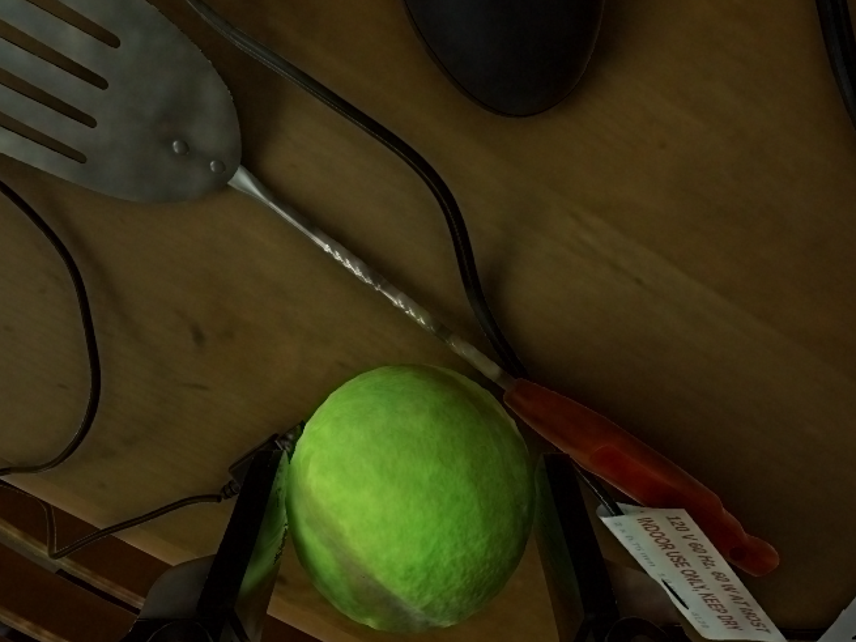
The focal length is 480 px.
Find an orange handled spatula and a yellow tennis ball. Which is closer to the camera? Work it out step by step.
Orange handled spatula: at (152, 89), depth ≈ 13.6 cm
Yellow tennis ball: at (454, 515), depth ≈ 9.4 cm
Comparison: 9.4 < 13.6
Answer: yellow tennis ball
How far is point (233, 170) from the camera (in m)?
0.152
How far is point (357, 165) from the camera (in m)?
0.156
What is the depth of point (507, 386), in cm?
15.4
